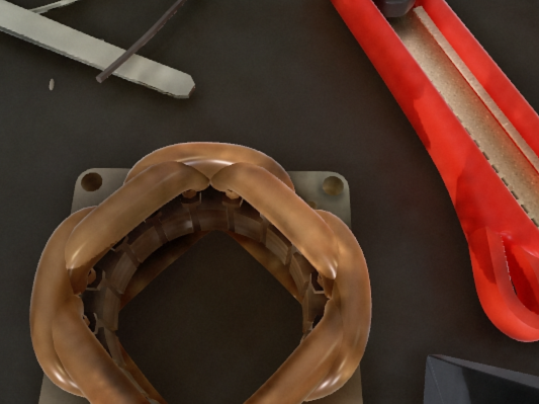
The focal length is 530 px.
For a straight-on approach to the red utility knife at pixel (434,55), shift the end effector 68 mm right and 74 mm up.
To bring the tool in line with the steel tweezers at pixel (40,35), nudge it left.
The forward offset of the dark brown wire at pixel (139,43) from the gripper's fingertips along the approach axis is 67 mm.
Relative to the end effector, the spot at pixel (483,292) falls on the right.
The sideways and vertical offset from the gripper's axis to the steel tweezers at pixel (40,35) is 55 mm left and 80 mm up.
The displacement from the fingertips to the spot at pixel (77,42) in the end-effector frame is 44 mm left, 78 mm up and 69 mm forward.
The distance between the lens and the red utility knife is 164 mm.
